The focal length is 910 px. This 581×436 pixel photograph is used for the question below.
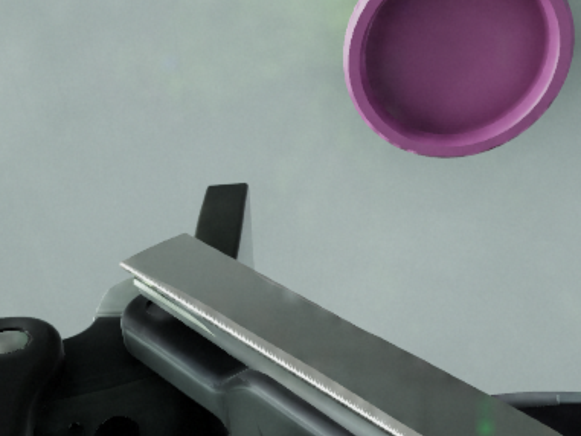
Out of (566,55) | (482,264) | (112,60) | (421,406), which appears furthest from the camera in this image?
(482,264)

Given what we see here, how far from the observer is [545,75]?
0.201m

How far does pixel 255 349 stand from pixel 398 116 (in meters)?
0.125

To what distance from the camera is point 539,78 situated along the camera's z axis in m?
0.203

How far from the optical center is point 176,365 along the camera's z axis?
104 mm

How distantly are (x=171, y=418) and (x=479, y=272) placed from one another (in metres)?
0.183

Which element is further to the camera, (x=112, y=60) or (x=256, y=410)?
(x=112, y=60)

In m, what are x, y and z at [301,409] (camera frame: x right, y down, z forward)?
(0.001, 0.018, 0.087)

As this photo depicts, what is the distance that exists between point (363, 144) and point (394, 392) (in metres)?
0.185

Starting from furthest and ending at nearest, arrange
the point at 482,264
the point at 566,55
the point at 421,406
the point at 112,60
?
the point at 482,264 → the point at 112,60 → the point at 566,55 → the point at 421,406

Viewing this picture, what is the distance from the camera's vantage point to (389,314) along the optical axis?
0.950ft

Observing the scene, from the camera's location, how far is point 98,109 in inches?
10.23

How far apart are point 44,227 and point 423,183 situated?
0.371 feet

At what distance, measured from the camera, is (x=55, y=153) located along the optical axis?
266 mm

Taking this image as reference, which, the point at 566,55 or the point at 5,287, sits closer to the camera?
the point at 566,55

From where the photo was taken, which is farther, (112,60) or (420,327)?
(420,327)

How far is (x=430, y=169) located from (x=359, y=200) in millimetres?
23

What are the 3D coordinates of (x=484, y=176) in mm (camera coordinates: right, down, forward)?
(57, -12, 267)

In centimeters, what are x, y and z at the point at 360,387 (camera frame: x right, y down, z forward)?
(0.6, 1.6, 8.3)

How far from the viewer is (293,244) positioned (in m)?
0.278

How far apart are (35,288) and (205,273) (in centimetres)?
19.4

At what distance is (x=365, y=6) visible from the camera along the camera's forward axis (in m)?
0.193

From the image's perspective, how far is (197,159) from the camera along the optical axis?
0.266 meters
